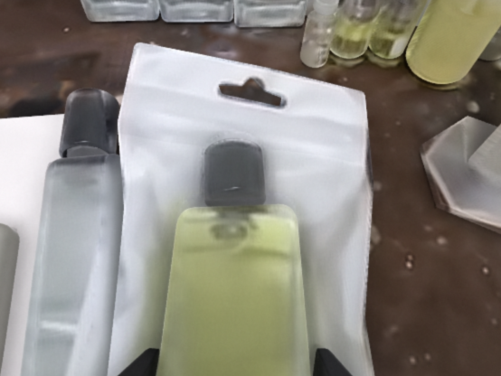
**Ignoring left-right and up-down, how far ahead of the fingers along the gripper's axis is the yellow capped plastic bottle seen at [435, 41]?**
about 9.9 centimeters

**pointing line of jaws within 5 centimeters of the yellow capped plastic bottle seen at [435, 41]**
no

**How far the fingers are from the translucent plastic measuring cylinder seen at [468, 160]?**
about 12.4 centimeters

